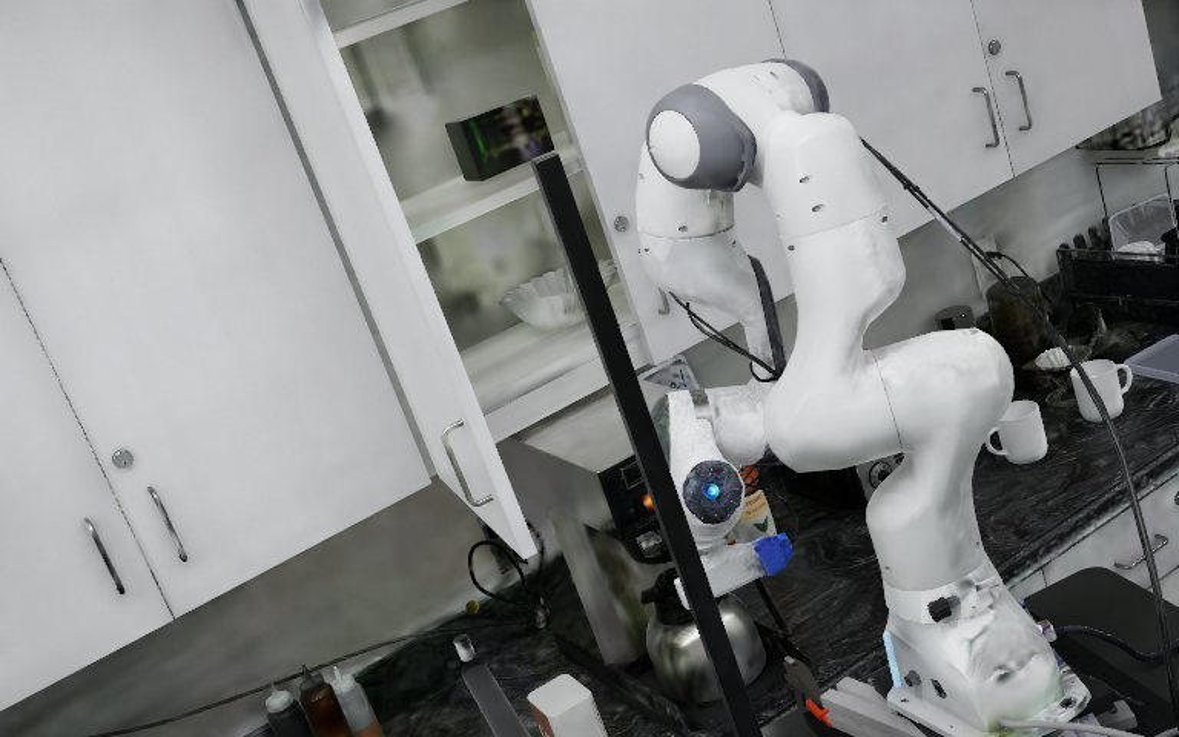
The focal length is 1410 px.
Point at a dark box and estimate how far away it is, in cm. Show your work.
Location: (496, 138)
Opposite edges: (456, 154), (546, 121)
Size in the image = √((546 − 456)² + (154 − 121)²) = 96 px
Physical size ≈ 15.2 cm
Depth = focal length × physical size / size in the image = 1410 × 15.2 / 96 = 223.2 cm
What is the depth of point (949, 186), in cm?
243.5
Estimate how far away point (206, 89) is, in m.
1.82
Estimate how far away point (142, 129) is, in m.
1.79
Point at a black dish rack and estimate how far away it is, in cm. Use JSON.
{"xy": [1145, 278], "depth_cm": 278.0}
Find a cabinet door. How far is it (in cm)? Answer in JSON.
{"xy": [458, 456], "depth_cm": 180.7}
